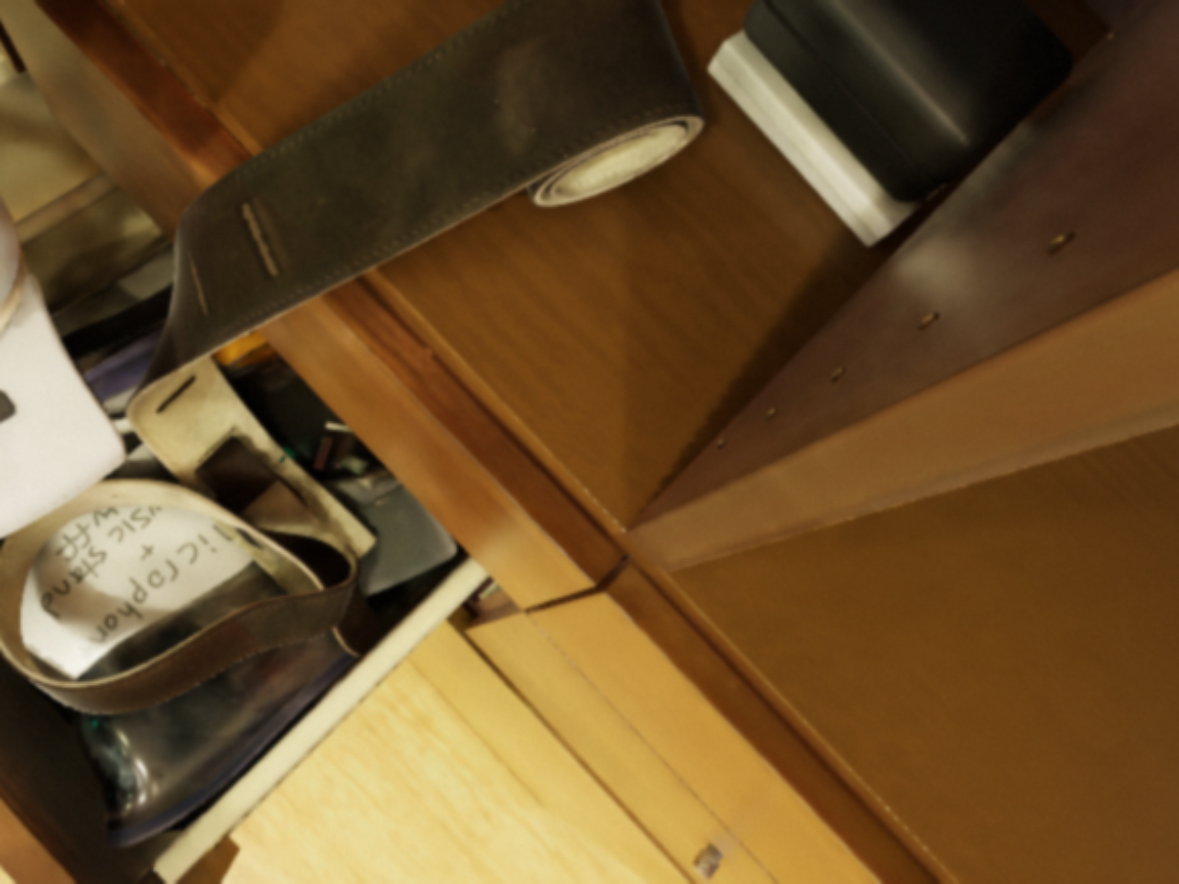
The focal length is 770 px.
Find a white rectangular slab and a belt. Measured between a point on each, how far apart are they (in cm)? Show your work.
White rectangular slab: at (879, 215), depth ≈ 29.9 cm
Belt: at (367, 174), depth ≈ 25.4 cm
Difference in the image plane ≈ 18.9 cm
Depth difference = 29.9 - 25.4 = 4.5 cm
Total distance = sqrt(difference in the image plane^2 + depth difference^2) = sqrt(18.9^2 + 4.5^2) = 19.4 cm
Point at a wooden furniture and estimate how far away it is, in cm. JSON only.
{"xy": [535, 510], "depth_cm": 26.8}
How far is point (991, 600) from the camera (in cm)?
28.5
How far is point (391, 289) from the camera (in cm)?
26.8
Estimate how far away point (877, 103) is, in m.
0.276
